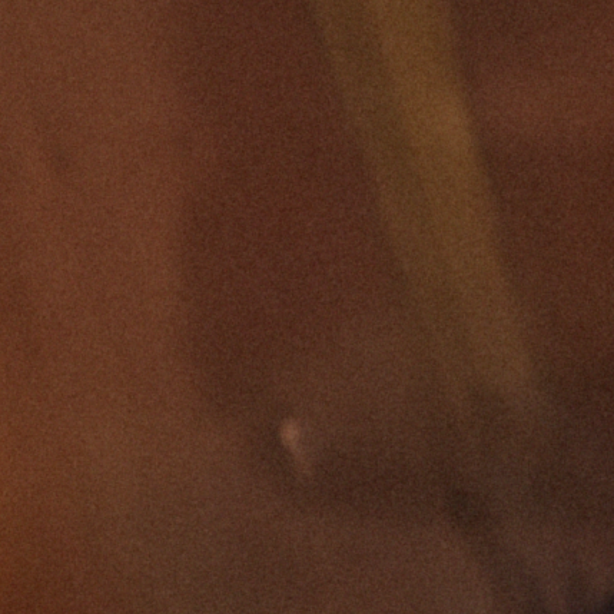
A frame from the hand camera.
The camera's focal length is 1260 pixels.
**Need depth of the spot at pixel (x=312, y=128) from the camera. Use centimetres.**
Around 16.2cm.

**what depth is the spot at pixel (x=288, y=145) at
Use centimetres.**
The depth is 16.2cm.

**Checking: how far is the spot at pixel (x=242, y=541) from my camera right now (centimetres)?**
The depth is 15.8cm.

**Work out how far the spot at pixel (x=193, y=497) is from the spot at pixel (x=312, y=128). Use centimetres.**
About 4.9cm apart.

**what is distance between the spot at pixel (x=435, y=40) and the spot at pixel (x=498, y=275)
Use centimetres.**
Around 3.0cm, point to point.

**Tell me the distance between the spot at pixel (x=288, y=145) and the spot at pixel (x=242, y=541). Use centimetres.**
5.0cm

